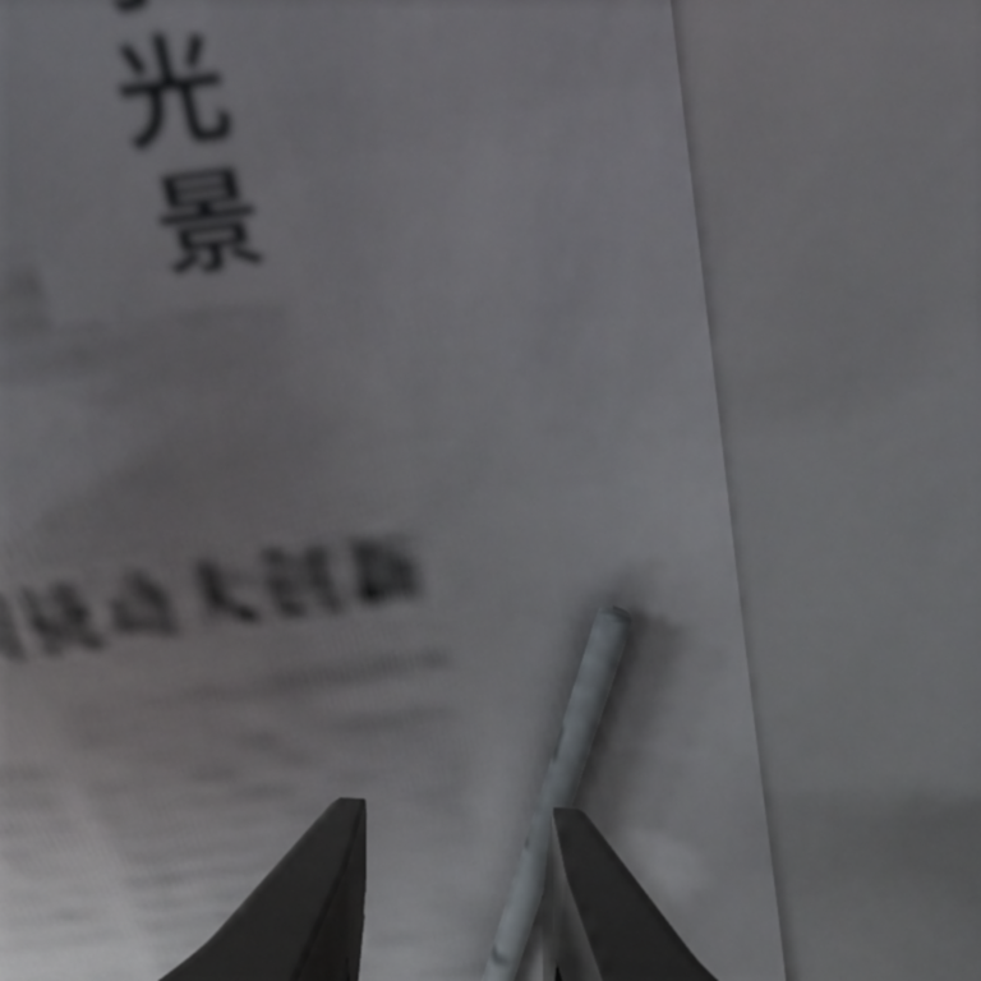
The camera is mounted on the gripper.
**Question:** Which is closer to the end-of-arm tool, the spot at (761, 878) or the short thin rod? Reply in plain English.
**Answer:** For the spot at (761, 878) versus the short thin rod, the item nearer the tool tip is the short thin rod.

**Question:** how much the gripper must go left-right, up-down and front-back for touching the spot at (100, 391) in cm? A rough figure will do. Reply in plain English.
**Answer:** To bring the fingertips to the spot at (100, 391), the gripper must move 4 centimetres to the left, 4 centimetres up and 3 centimetres forward.

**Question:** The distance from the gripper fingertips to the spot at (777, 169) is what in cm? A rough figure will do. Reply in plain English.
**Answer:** Measured from the fingertips, the spot at (777, 169) is 8 centimetres away.

